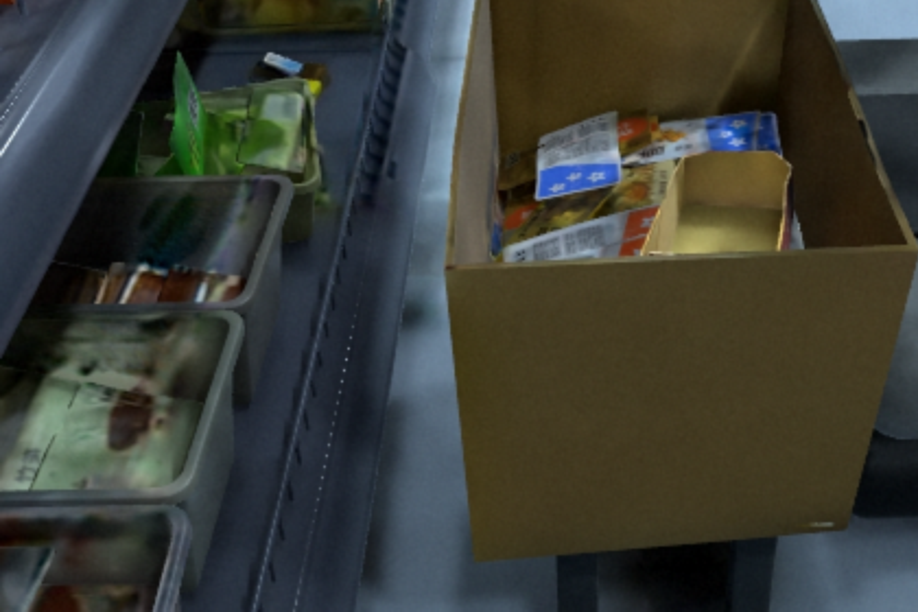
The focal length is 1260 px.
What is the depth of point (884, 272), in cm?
63.9
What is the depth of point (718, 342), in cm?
66.1
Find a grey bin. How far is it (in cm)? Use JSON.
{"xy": [143, 527], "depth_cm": 65.1}
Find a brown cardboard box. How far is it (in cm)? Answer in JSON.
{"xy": [748, 446], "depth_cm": 71.2}
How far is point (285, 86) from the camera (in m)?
1.102
